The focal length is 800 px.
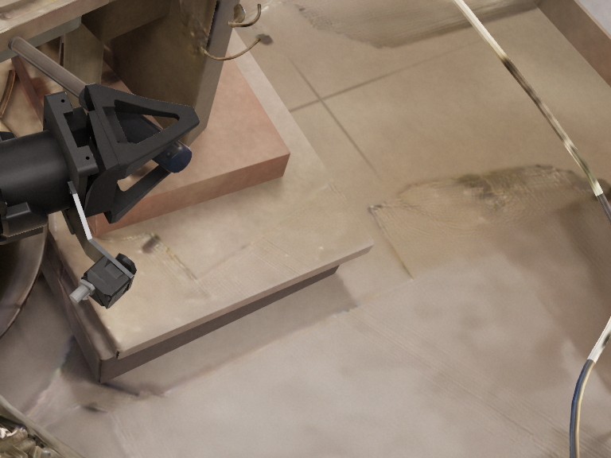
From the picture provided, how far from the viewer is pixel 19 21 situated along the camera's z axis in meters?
0.678

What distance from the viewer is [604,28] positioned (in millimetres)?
1548

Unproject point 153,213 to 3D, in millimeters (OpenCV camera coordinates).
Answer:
(-193, -20, 1011)

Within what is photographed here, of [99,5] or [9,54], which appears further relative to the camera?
[9,54]

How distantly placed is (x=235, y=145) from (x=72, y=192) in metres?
0.525

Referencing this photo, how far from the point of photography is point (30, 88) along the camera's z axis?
1021 millimetres

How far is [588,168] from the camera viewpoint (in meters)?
0.717

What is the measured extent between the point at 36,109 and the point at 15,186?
555 mm

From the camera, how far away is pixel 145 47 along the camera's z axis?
95.6 cm

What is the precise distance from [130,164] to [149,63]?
0.471 m

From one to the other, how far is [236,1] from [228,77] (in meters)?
0.254

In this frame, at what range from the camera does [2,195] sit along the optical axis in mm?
513

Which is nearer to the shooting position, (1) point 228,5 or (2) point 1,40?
(2) point 1,40

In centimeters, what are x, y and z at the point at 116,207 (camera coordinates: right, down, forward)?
(-14.1, -1.6, 59.5)

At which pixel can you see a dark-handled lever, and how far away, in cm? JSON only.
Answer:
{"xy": [44, 63], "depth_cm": 65.7}

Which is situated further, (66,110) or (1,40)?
(1,40)

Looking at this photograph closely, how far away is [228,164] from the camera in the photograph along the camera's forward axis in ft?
3.375

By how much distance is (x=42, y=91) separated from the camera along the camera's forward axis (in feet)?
3.289

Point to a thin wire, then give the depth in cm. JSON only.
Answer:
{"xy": [540, 102], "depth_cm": 70.7}
